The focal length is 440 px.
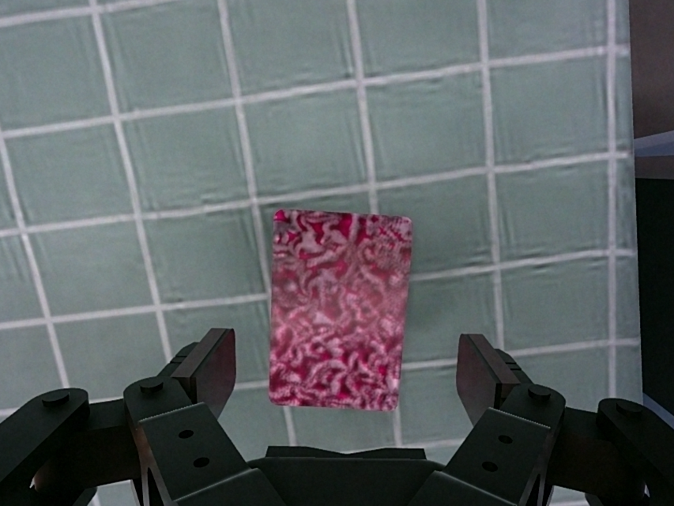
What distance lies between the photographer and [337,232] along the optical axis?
0.585 ft

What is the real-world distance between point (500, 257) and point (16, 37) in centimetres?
20.5

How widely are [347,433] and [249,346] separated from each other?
0.06 m

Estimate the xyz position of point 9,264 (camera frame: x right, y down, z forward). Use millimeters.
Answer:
(-135, 5, 187)

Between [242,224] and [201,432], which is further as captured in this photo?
[242,224]

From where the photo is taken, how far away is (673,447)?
84 mm

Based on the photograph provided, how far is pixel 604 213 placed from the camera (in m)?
0.17

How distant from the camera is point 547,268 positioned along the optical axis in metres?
0.18

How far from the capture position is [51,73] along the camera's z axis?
0.564 feet

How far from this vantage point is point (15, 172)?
180 mm

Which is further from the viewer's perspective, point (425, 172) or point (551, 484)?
point (425, 172)

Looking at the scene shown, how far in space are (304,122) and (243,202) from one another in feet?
0.13

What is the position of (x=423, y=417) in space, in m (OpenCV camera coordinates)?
(0.038, 0.073, 0.193)

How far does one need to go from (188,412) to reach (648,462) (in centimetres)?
8.9

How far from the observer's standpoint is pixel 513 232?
0.17m

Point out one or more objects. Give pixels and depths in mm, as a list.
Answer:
- pink patterned card (356,299): 183 mm

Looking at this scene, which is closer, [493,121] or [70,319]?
[493,121]

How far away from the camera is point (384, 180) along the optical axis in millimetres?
174
